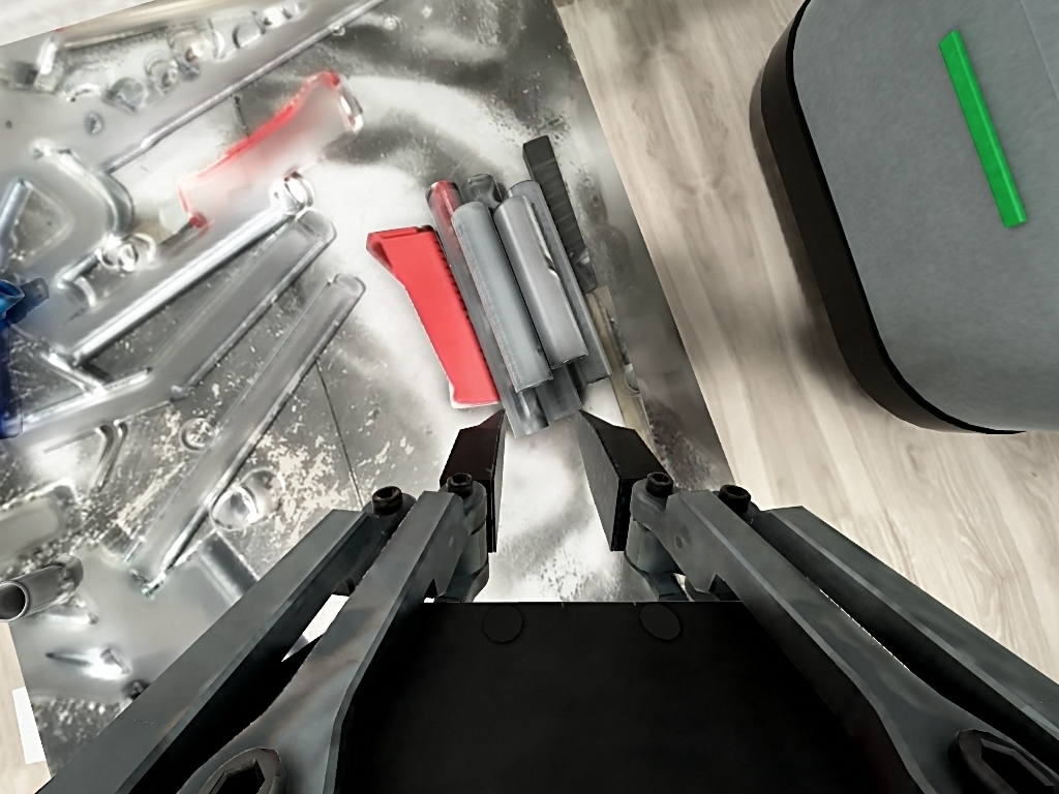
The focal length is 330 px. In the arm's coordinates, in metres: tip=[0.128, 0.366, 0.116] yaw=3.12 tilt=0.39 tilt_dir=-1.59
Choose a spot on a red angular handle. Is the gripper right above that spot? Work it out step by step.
Red angular handle: at (469, 379)
Spot straight below the gripper: (534, 415)
Error right in the image ≈ -0.038 m
Error up in the image ≈ 0.020 m
Image right, in the arm's axes = (cos(yaw), sin(yaw)) = (cos(3.12), sin(3.12)) = (-1.000, 0.022)
Image up, in the arm's axes = (-sin(yaw), cos(yaw)) = (-0.022, -1.000)
Move = error right × image right + error up × image up = -0.038 × (-1.000, 0.022) + 0.020 × (-0.022, -1.000) = (0.038, -0.021) m
Goal = tip + move = (0.128, 0.366) + (0.038, -0.021) = (0.166, 0.345) m
Distance to move = √(0.038² + (-0.021)²) = 0.043 m
Lined up (within 0.02 m)? 0.043 ≥ 0.02, so no
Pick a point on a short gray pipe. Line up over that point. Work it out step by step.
Short gray pipe: at (568, 334)
Spot straight below the gripper: (534, 415)
Error right in the image ≈ 0.016 m
Error up in the image ≈ 0.041 m
Image right, in the arm's axes = (cos(yaw), sin(yaw)) = (cos(3.12), sin(3.12)) = (-1.000, 0.022)
Image up, in the arm's axes = (-sin(yaw), cos(yaw)) = (-0.022, -1.000)
Move = error right × image right + error up × image up = 0.016 × (-1.000, 0.022) + 0.041 × (-0.022, -1.000) = (-0.017, -0.041) m
Goal = tip + move = (0.128, 0.366) + (-0.017, -0.041) = (0.111, 0.325) m
Distance to move = √((-0.017)² + (-0.041)²) = 0.044 m
Lined up before moving (within 0.02 m)? 0.044 ≥ 0.02, so no
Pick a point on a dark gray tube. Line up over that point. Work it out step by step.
Dark gray tube: at (21, 600)
Spot straight below the gripper: (534, 415)
Error right in the image ≈ -0.294 m
Error up in the image ≈ -0.107 m
Image right, in the arm's axes = (cos(yaw), sin(yaw)) = (cos(3.12), sin(3.12)) = (-1.000, 0.022)
Image up, in the arm's axes = (-sin(yaw), cos(yaw)) = (-0.022, -1.000)
Move = error right × image right + error up × image up = -0.294 × (-1.000, 0.022) + (-0.107) × (-0.022, -1.000) = (0.296, 0.101) m
Goal = tip + move = (0.128, 0.366) + (0.296, 0.101) = (0.424, 0.467) m
Distance to move = √(0.296² + 0.101²) = 0.313 m
Lined up before moving (within 0.02 m)? 0.313 ≥ 0.02, so no
